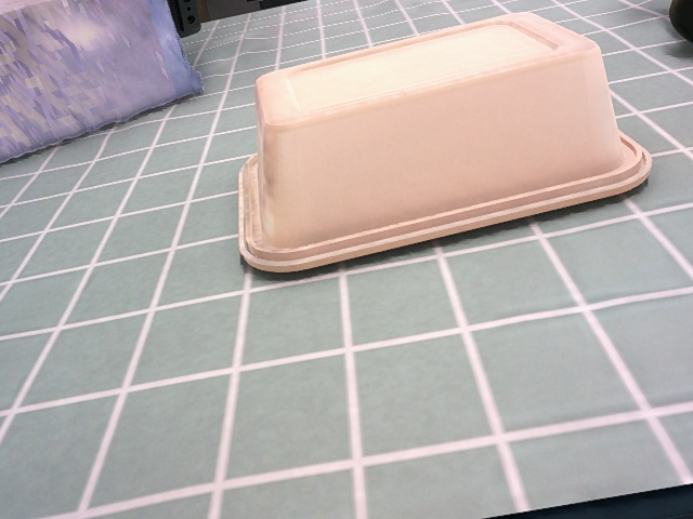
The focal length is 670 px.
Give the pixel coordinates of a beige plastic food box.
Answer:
[331,176]

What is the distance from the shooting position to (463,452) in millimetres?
177

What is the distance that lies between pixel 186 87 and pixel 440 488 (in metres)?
0.416

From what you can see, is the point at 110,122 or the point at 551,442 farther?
the point at 110,122

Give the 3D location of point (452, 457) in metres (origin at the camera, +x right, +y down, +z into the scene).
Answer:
(0.028, 0.052, 0.177)

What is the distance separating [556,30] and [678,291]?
0.439 ft

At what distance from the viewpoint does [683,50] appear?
40.0 centimetres

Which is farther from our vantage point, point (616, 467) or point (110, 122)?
point (110, 122)

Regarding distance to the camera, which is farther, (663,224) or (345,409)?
(663,224)

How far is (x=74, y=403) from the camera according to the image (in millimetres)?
226

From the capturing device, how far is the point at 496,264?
0.249 meters

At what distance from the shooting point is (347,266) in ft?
0.877

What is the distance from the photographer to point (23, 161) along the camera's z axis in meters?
0.461

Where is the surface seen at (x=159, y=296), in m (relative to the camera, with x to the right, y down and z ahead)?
(-0.077, 0.015, 0.275)

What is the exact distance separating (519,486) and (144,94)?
0.416 m

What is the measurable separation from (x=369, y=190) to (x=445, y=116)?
0.136 feet

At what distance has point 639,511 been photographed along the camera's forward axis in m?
0.157

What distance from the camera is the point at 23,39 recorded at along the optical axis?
0.434m
